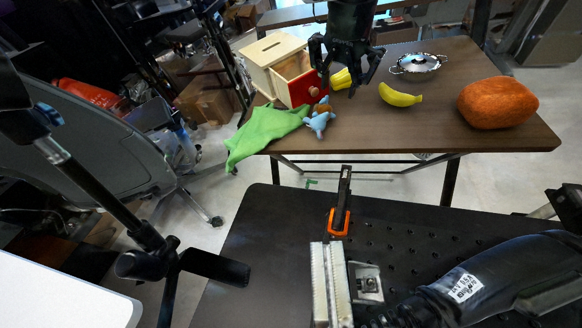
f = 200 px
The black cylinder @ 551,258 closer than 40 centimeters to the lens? yes
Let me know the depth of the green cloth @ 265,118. ~50.3 centimeters
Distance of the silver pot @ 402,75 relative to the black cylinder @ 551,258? ~46.1 centimeters
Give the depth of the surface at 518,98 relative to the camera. ~33.5 centimeters
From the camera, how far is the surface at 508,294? ~18.0 centimeters
